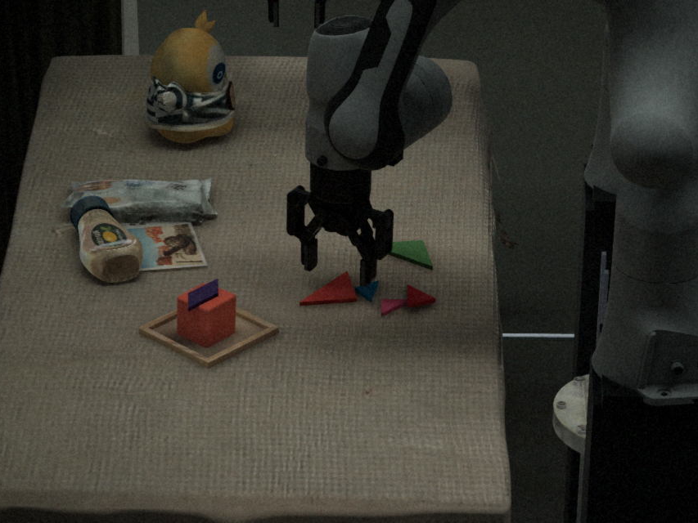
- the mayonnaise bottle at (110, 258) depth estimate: 12 feet
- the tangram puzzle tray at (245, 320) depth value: 12 feet
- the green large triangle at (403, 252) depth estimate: 12 feet
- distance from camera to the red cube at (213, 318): 11 feet
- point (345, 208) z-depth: 12 feet
